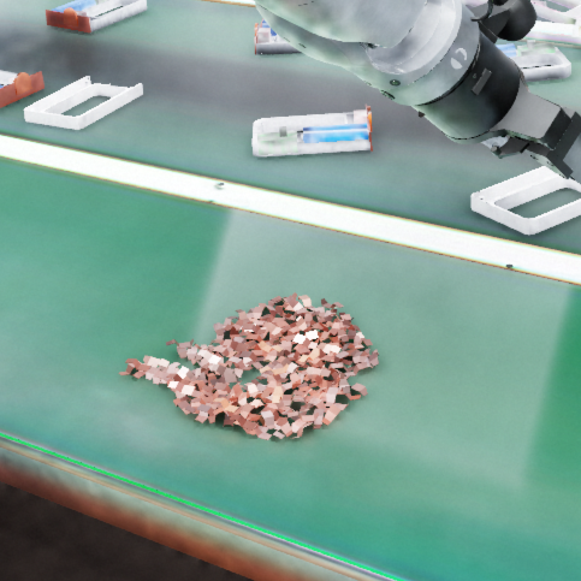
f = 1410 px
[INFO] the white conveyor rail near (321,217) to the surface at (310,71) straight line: 13 inches
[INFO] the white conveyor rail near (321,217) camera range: 41 inches
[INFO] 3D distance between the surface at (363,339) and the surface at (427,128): 14 inches
